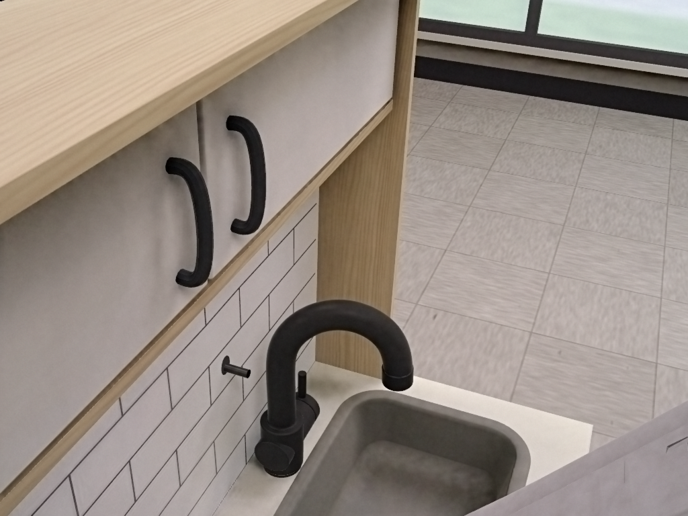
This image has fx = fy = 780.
With pixel <9, 433> set to zero depth, pixel <314, 209> sits at 0.429 metres.
The segment joining pixel <234, 145> and pixel <314, 209> has a length of 0.317 metres.
The camera sees pixel <259, 41> at a depth of 0.283 metres.
Looking at pixel <234, 145> and pixel <218, 21>, the camera sits closer to pixel <218, 21>.
Ranking pixel <116, 216> and pixel <613, 357> by depth, the farther comes out as pixel <613, 357>.
The distance from pixel <218, 21> to pixel <259, 41> is 0.026 metres.
